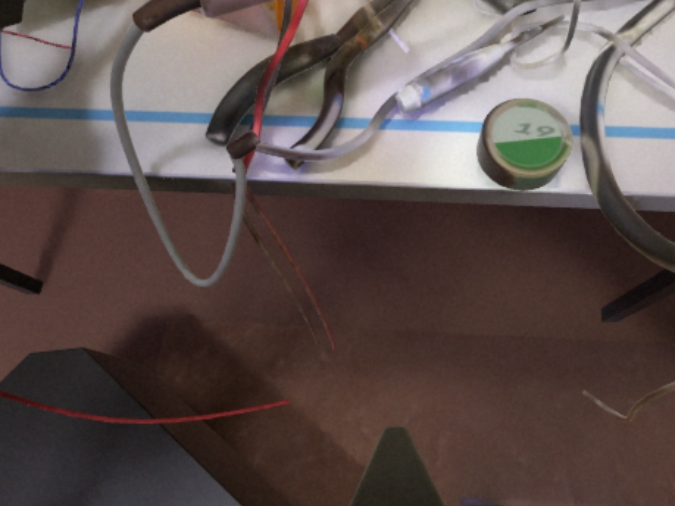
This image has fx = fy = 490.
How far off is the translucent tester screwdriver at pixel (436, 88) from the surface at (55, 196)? 1225mm
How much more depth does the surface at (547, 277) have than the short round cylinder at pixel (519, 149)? 791mm
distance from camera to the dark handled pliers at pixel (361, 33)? 312mm
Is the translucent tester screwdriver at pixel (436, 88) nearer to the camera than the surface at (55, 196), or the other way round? the translucent tester screwdriver at pixel (436, 88)
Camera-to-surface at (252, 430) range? 1010mm
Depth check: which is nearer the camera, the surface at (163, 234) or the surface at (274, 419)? the surface at (163, 234)
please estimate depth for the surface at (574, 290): 1030mm
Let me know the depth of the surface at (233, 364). 1063mm
